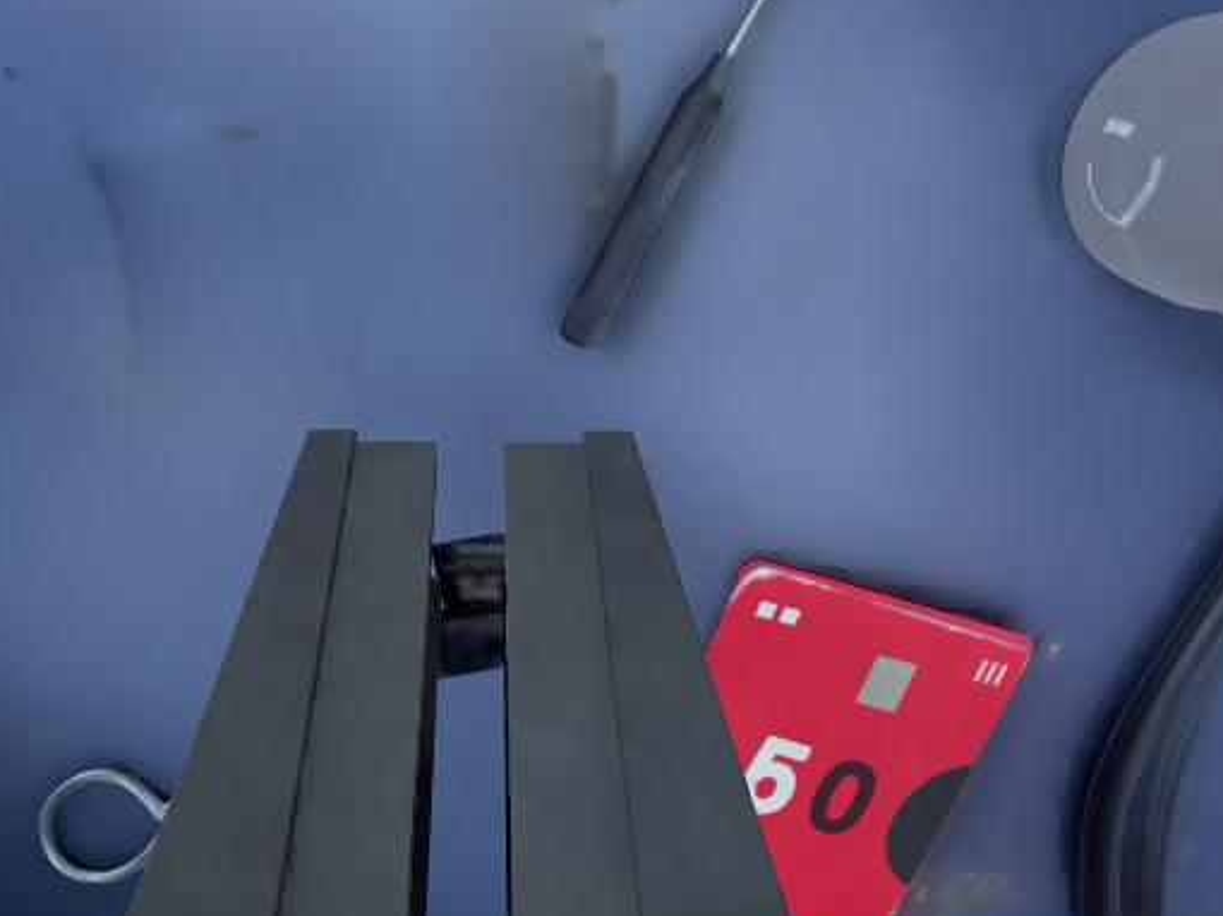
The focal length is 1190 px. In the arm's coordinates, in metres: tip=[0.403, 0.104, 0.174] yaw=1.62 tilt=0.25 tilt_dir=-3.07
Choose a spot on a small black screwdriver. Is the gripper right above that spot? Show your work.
Small black screwdriver: pixel (677, 169)
Spot straight below the gripper: (482, 309)
Error right in the image: about 0.031 m
Error up in the image: about 0.024 m
Image right, in the arm's axes = (cos(yaw), sin(yaw)) = (cos(1.62), sin(1.62)) = (-0.049, 0.999)
Image up, in the arm's axes = (-sin(yaw), cos(yaw)) = (-0.999, -0.049)
Move = error right * image right + error up * image up = 0.031 * (-0.049, 0.999) + 0.024 * (-0.999, -0.049) = (-0.025, 0.030) m
Target = tip + move = (0.403, 0.104) + (-0.025, 0.030) = (0.378, 0.134) m
Distance to move = sqrt((-0.025)^2 + 0.030^2) = 0.039 m
Lined up (within 0.02 m)? 0.039 >= 0.02, so no
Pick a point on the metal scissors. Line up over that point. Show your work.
Metal scissors: pixel (159, 806)
Spot straight below the gripper: (482, 309)
Error right in the image: about -0.064 m
Error up in the image: about -0.100 m
Image right, in the arm's axes = (cos(yaw), sin(yaw)) = (cos(1.62), sin(1.62)) = (-0.049, 0.999)
Image up, in the arm's axes = (-sin(yaw), cos(yaw)) = (-0.999, -0.049)
Move = error right * image right + error up * image up = -0.064 * (-0.049, 0.999) + (-0.100) * (-0.999, -0.049) = (0.103, -0.059) m
Target = tip + move = (0.403, 0.104) + (0.103, -0.059) = (0.506, 0.045) m
Distance to move = sqrt(0.103^2 + (-0.059)^2) = 0.119 m
Lined up to begin with (within 0.02 m)? 0.119 >= 0.02, so no
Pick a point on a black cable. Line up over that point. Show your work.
Black cable: pixel (1142, 727)
Spot straight below the gripper: (482, 309)
Error right in the image: about 0.120 m
Error up in the image: about -0.076 m
Image right, in the arm's axes = (cos(yaw), sin(yaw)) = (cos(1.62), sin(1.62)) = (-0.049, 0.999)
Image up, in the arm's axes = (-sin(yaw), cos(yaw)) = (-0.999, -0.049)
Move = error right * image right + error up * image up = 0.120 * (-0.049, 0.999) + (-0.076) * (-0.999, -0.049) = (0.070, 0.124) m
Target = tip + move = (0.403, 0.104) + (0.070, 0.124) = (0.473, 0.228) m
Distance to move = sqrt(0.070^2 + 0.124^2) = 0.142 m
Lined up to begin with (within 0.02 m)? 0.142 >= 0.02, so no
